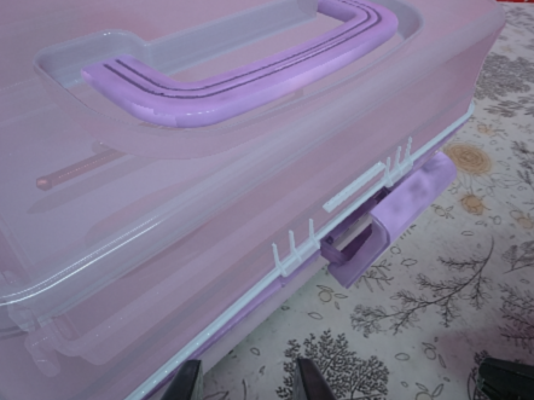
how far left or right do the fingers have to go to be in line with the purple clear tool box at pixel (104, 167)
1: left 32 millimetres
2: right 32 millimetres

1

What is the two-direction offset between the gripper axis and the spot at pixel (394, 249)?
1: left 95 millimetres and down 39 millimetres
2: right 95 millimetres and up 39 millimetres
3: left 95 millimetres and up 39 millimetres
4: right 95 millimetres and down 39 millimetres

4

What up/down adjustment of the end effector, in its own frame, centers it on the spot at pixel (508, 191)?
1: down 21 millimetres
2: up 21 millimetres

1

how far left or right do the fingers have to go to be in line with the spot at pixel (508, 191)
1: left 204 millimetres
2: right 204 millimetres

2

